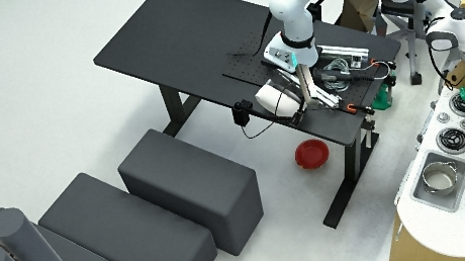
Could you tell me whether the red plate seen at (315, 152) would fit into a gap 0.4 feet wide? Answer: no
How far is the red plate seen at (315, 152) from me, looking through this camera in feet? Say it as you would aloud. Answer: ten feet
